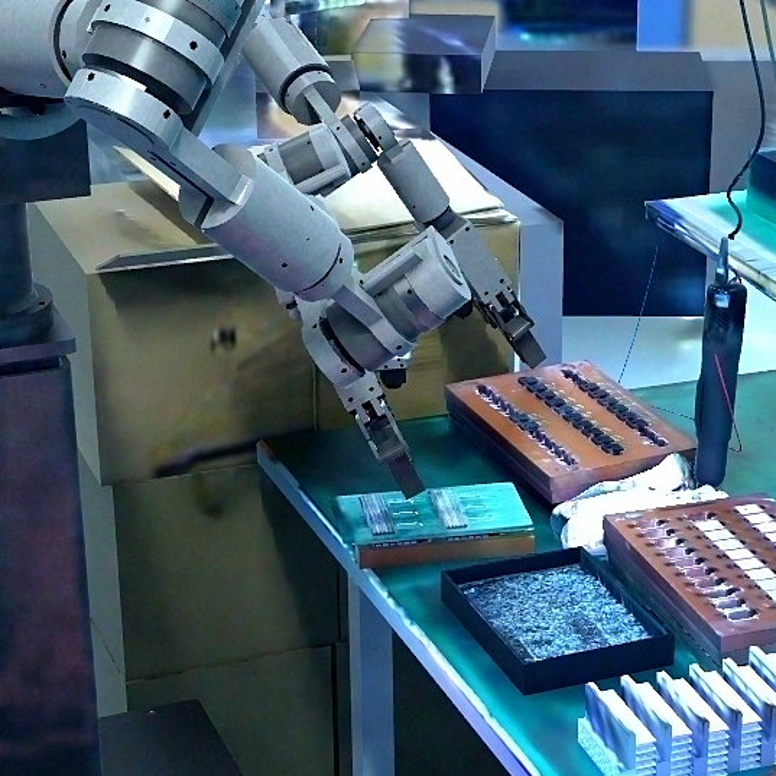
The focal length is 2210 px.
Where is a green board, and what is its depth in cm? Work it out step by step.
Position in the image: (506, 506)
Opposite edges: (335, 520), (522, 505)
Span in pixels = √((522 - 335)² + (520 - 505)²) = 188 px
True span ≈ 20.0 cm
Depth = focal length · true span / span in pixels = 2210 · 20.0 / 188 = 235.1 cm
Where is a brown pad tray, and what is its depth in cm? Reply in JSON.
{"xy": [698, 571], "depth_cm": 217.1}
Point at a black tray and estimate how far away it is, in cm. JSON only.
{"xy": [600, 665], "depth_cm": 206.1}
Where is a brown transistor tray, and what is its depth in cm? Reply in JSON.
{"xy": [551, 444], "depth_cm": 246.8}
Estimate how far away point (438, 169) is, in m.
2.85
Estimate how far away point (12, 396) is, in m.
2.06
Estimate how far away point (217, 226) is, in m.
1.70
